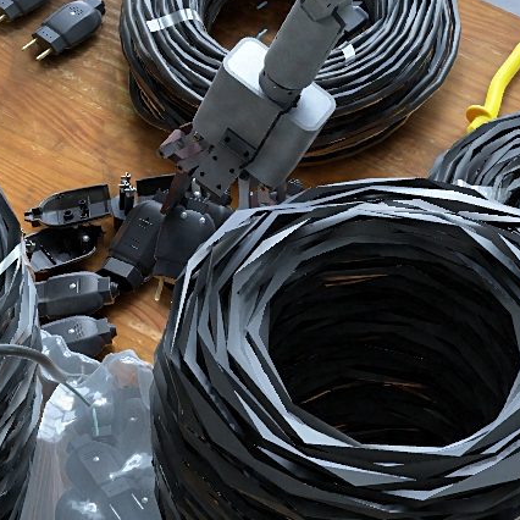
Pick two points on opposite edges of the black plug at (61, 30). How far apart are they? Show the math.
True size ~ 7.4 cm
Edges: (38, 46), (104, 2)
Size in pixels = sqrt((104 - 38)**2 + (46 - 2)**2) = 79 px
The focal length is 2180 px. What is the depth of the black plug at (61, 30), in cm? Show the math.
Distance = focal length * true size / size in pixels = 2180 * 7.4 / 79 = 204.2 cm
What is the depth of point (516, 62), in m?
1.993
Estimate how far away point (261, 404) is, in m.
1.328
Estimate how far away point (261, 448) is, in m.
1.312
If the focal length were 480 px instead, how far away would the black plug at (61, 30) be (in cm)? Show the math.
Distance = focal length * true size / size in pixels = 480 * 7.4 / 79 = 45.0 cm
